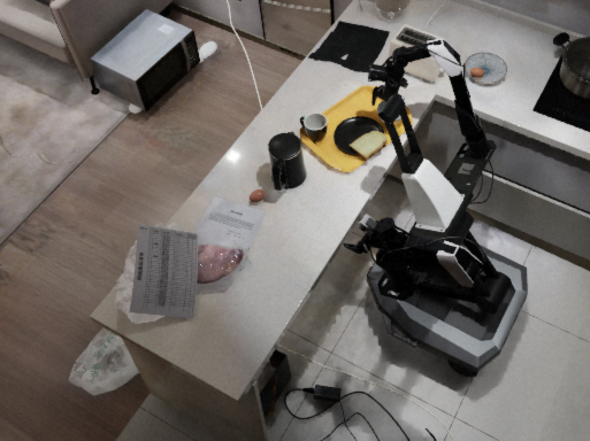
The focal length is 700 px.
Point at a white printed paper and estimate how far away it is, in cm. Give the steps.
Position in the image: (238, 221)
Edge pixels: (201, 218), (255, 234)
Size in the image = √((255 - 201)² + (234 - 218)²) = 56 px
Actual size ≈ 21.1 cm
Depth = focal length × actual size / size in the image = 700 × 21.1 / 56 = 263.8 cm
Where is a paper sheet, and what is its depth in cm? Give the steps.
Position in the image: (154, 268)
Edge pixels: (161, 315), (170, 229)
Size in the image = √((170 - 161)² + (315 - 229)²) = 86 px
Actual size ≈ 29.5 cm
Depth = focal length × actual size / size in the image = 700 × 29.5 / 86 = 240.1 cm
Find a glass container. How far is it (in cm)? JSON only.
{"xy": [383, 0], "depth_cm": 323.3}
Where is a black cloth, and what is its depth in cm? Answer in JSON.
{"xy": [354, 36], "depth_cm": 314.4}
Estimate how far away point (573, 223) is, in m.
3.146
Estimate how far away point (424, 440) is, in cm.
289.9
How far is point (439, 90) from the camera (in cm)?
294.9
